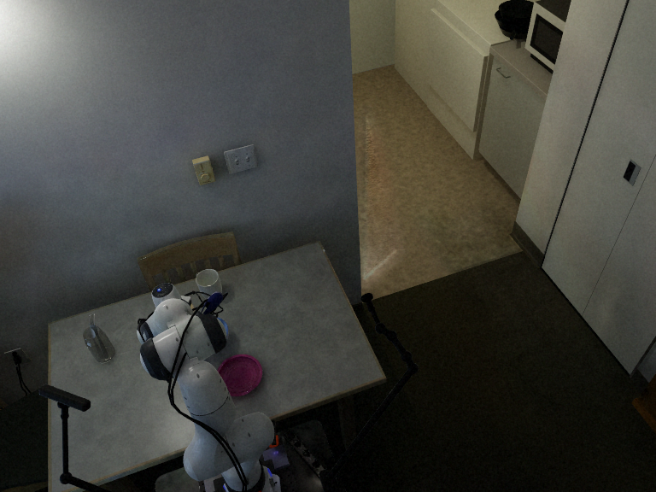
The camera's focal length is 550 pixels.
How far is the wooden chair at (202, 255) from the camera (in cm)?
234.6
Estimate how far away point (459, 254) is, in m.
3.410
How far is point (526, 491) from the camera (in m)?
2.443
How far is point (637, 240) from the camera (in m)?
2.441
